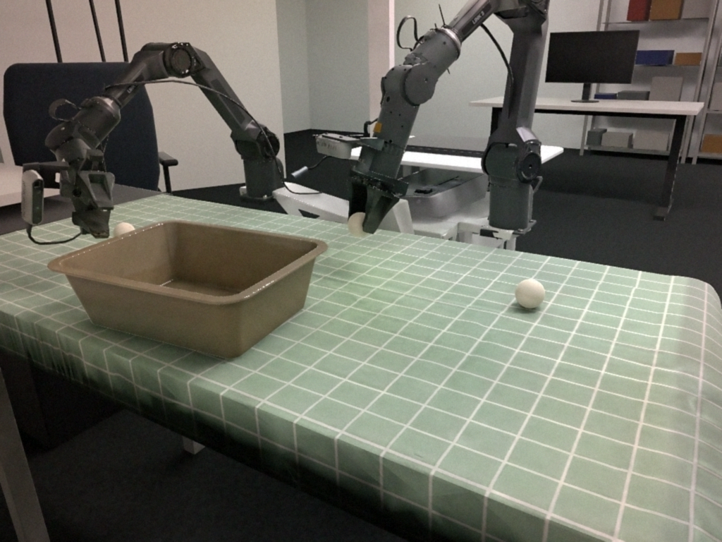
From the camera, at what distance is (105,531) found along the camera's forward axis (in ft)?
4.341

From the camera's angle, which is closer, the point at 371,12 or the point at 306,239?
the point at 306,239

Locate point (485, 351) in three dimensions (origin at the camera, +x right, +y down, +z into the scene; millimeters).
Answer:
(148, 96, 655)

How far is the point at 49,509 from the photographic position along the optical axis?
54.69 inches

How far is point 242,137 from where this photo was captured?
1.244m

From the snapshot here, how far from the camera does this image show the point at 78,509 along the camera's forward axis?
54.65 inches

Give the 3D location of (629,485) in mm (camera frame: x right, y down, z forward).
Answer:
(220, 176, 451)

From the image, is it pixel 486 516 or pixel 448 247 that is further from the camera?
pixel 448 247

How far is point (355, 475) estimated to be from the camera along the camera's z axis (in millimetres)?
512

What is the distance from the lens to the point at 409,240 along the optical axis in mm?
1057

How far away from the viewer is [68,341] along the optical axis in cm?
70.5

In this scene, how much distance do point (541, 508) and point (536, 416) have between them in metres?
0.122

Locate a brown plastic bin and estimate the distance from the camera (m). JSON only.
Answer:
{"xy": [197, 297], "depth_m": 0.591}

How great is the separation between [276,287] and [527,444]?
1.100 feet

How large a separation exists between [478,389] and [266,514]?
986 millimetres

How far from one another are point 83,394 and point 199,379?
1.258m

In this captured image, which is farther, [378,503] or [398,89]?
[398,89]

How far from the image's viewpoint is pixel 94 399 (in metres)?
1.684
